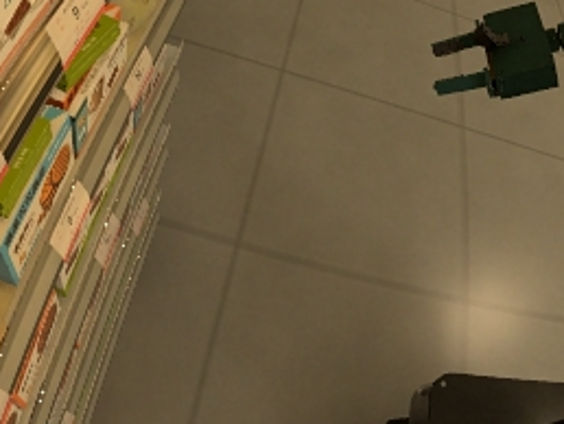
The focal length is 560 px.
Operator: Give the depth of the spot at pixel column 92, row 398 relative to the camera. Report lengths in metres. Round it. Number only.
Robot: 1.3
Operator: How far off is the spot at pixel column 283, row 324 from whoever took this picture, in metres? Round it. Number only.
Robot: 1.7
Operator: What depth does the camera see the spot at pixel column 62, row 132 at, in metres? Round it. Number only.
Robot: 0.5
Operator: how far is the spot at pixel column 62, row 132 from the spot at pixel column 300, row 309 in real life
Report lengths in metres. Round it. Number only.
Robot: 1.3
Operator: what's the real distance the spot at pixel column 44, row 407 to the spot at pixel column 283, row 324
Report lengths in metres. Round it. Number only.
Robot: 1.0
